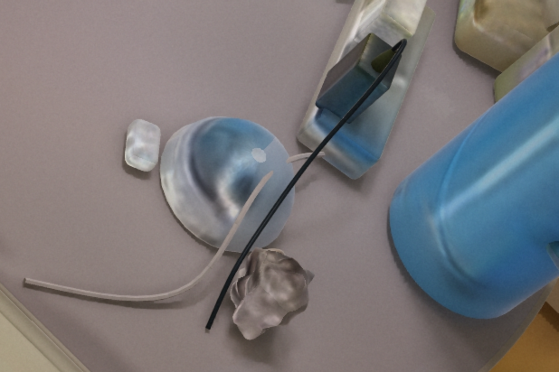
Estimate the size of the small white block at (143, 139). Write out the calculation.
Physical span: about 3.7 cm
Opposite edges: (140, 169), (145, 121)
Apparent span = sqrt((145 - 140)^2 + (169 - 121)^2) = 48 px
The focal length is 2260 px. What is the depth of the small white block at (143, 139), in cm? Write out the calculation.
Depth = focal length * physical span / apparent span = 2260 * 3.7 / 48 = 174.2 cm
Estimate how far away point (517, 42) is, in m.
1.876
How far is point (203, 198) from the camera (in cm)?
164.0
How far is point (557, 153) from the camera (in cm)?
160.5
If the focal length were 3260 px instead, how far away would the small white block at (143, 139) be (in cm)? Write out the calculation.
Depth = focal length * physical span / apparent span = 3260 * 3.7 / 48 = 251.3 cm
